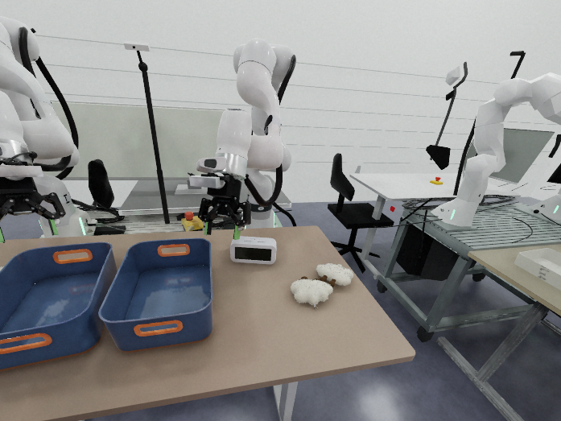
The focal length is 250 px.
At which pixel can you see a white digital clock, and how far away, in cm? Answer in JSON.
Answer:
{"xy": [238, 253], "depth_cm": 73.1}

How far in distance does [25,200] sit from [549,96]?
73.34 inches

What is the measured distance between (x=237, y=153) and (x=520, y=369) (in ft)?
6.764

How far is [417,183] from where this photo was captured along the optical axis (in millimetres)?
2160

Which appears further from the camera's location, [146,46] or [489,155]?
[489,155]

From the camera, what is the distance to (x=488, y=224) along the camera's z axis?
1.573 metres

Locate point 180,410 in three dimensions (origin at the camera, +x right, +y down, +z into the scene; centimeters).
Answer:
(-48.5, 97.1, 105.7)

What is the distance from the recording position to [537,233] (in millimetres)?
1498

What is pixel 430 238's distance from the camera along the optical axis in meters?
1.695

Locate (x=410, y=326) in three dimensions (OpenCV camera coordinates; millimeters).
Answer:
(908, 836, 1676)

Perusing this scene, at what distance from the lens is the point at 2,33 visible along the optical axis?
72.5 cm

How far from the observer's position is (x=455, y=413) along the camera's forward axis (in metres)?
1.152

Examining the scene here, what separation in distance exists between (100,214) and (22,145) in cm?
80.9

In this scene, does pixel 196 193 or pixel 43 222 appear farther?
pixel 196 193

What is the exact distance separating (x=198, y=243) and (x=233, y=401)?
96.9cm

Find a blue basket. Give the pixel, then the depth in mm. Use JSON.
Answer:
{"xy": [39, 322], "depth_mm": 475}

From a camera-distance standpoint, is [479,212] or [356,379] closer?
[356,379]

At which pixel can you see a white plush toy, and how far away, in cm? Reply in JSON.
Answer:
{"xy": [317, 290], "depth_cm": 59.8}

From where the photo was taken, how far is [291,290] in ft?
2.030

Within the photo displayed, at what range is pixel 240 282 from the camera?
65.7 cm
